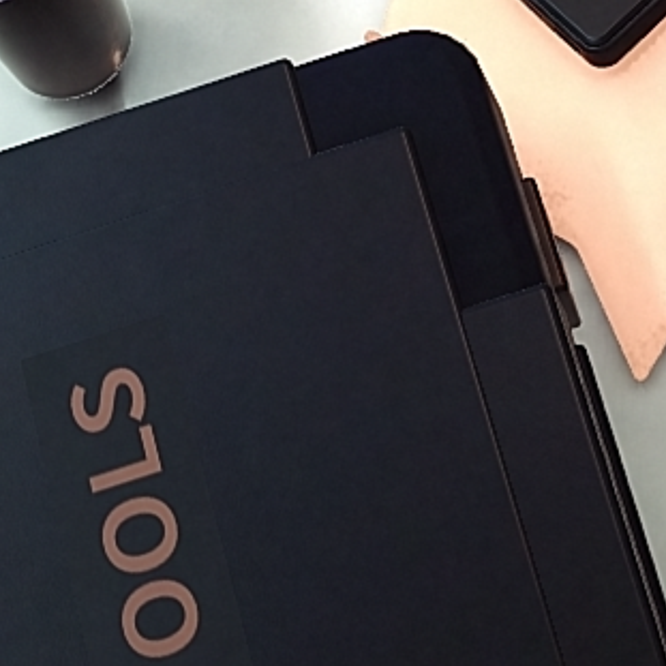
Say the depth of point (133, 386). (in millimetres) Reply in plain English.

1051 mm, roughly.

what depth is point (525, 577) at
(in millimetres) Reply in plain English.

Roughly 1001 mm from the viewpoint.

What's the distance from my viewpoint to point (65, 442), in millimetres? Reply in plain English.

That's 1049 mm.

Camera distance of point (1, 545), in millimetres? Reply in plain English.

About 1040 mm.

